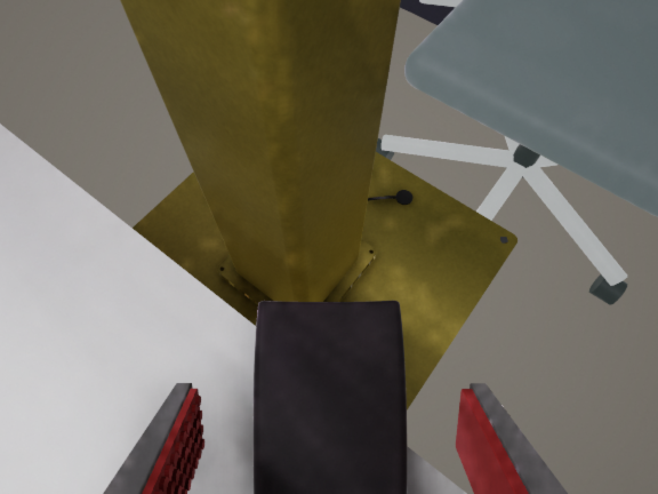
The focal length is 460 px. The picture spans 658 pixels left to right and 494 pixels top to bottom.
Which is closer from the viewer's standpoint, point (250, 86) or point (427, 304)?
point (250, 86)

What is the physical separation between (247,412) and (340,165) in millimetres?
270

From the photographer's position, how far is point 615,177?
58.2 centimetres

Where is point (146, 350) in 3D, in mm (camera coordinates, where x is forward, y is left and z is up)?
(180, 73, -41)

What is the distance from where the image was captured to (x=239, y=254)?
1.917ft

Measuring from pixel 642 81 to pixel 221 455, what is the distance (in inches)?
28.48

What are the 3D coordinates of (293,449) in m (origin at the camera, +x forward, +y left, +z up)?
(0.137, 0.011, -0.061)

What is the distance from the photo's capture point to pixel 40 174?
0.710 feet

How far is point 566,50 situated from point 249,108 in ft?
1.869

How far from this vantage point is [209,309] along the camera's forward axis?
7.37 inches

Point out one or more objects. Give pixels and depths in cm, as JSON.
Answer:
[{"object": "black seat belt buckle", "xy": [329, 435], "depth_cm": 13.8}]

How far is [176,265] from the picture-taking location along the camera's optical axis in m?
0.196

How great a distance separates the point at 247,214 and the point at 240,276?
0.828 feet

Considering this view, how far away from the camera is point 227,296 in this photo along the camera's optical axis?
675 millimetres

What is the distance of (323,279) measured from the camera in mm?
588

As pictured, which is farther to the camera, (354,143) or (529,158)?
(529,158)

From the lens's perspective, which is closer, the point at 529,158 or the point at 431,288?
the point at 431,288

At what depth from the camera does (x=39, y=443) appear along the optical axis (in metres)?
0.164
